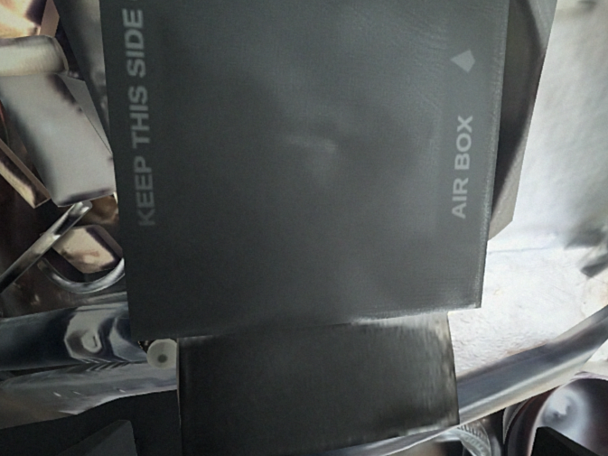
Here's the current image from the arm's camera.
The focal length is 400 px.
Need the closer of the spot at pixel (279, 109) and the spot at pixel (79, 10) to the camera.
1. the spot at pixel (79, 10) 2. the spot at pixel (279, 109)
2
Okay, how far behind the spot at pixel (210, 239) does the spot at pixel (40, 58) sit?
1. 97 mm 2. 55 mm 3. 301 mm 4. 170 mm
2
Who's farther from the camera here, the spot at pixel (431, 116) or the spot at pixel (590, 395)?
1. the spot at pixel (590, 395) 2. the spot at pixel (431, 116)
1
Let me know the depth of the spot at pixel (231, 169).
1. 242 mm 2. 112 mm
2
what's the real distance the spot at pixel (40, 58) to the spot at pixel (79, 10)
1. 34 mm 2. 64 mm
1
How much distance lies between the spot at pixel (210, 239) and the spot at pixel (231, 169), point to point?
21 mm
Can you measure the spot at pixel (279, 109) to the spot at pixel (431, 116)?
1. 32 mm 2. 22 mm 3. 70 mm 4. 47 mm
4
